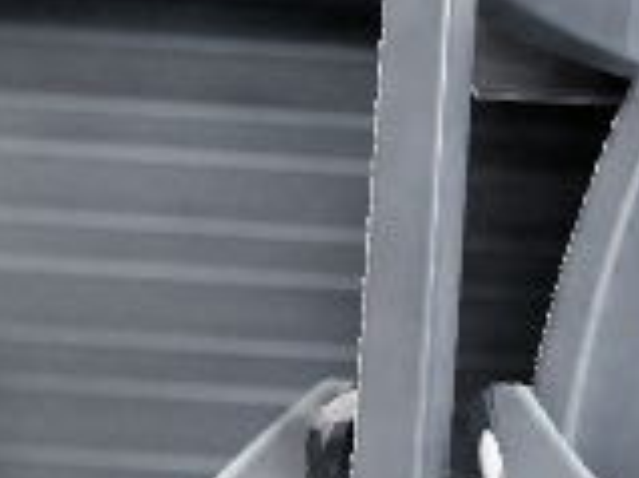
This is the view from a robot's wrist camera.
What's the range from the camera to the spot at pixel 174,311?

18.6 cm.

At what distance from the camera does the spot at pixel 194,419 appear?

18.4 cm.

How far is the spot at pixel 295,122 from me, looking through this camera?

18.8 cm.

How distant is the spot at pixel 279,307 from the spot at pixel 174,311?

0.8 cm.

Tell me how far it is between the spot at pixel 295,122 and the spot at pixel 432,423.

7.8 cm.

